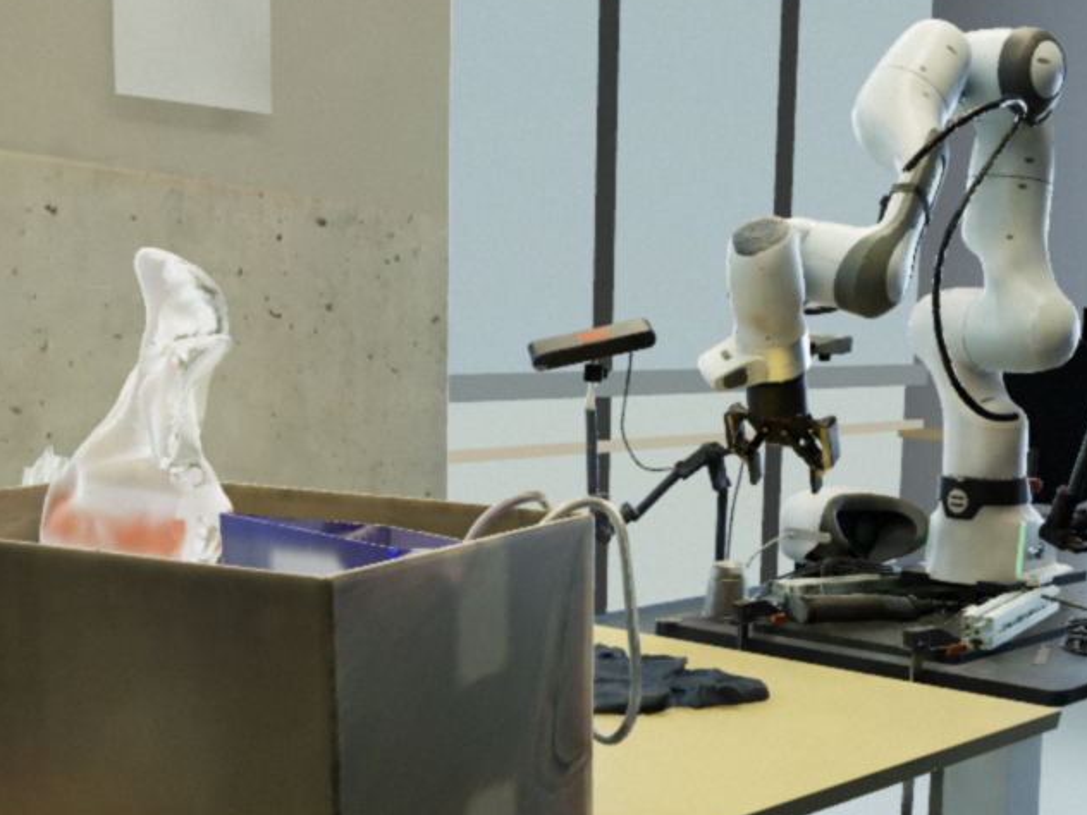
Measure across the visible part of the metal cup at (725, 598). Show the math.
Physical span ≈ 8.6 cm
Edge pixels: (722, 620), (732, 560)
Apparent span = sqrt((732 - 722)^2 + (620 - 560)^2) = 61 px
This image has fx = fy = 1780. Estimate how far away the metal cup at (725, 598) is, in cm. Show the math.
Depth = focal length * physical span / apparent span = 1780 * 8.6 / 61 = 251.0 cm
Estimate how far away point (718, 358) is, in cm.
210.8
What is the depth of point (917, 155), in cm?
205.6
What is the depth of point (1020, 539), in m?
2.360
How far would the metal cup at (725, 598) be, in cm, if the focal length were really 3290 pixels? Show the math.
Depth = focal length * physical span / apparent span = 3290 * 8.6 / 61 = 463.8 cm
